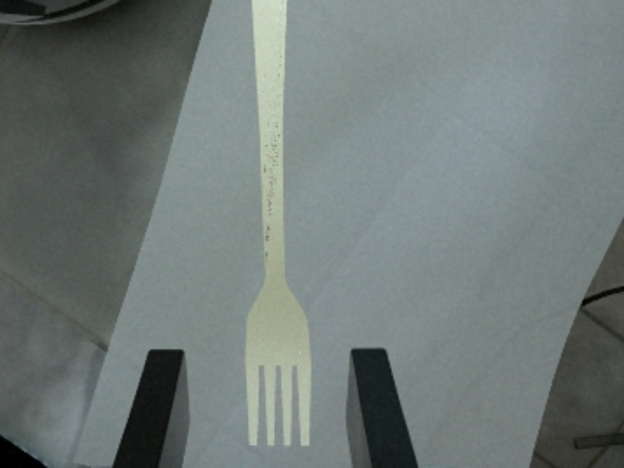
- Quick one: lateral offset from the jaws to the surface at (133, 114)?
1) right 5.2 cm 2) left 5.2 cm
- 2
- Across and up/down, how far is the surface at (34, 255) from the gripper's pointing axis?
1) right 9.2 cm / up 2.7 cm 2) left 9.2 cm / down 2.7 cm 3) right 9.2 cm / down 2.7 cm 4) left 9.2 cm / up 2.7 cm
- 2
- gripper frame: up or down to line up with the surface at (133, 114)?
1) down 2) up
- 2
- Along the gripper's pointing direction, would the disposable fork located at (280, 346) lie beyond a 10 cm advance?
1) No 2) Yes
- 1
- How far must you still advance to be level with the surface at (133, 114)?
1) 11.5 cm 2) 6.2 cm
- 1
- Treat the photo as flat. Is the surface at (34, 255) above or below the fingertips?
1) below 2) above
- 2
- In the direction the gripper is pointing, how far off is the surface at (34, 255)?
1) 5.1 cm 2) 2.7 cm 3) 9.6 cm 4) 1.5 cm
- 3
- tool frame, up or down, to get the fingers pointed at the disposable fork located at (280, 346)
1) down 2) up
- 1
